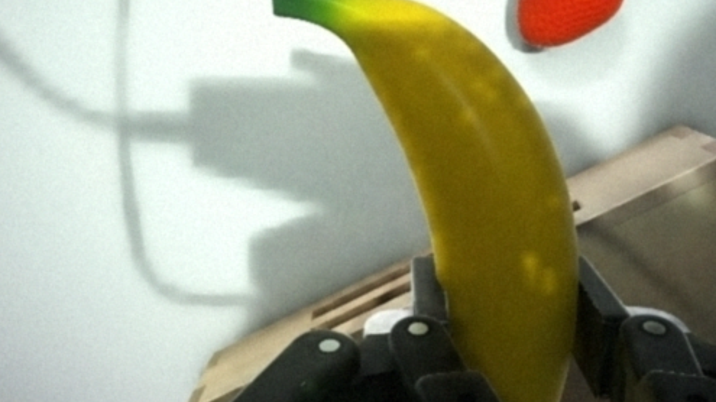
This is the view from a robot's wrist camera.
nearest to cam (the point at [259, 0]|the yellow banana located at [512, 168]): The yellow banana located at [512, 168]
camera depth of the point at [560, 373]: 0.147 meters
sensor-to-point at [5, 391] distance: 0.360 meters
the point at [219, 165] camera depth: 0.310 meters
